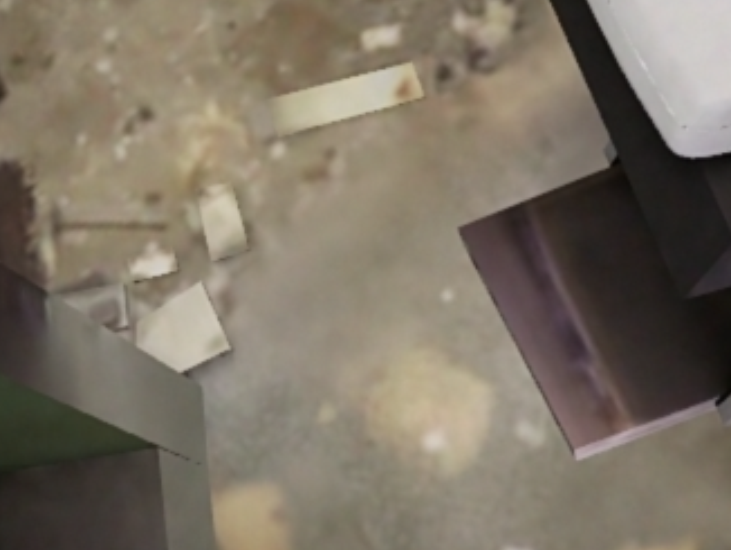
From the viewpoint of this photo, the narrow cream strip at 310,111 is 51.8 in away.
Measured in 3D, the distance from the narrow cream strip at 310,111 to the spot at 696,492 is 18.0 in.
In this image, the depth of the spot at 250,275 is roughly 50.8 in.
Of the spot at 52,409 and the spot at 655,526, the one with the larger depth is the spot at 655,526.
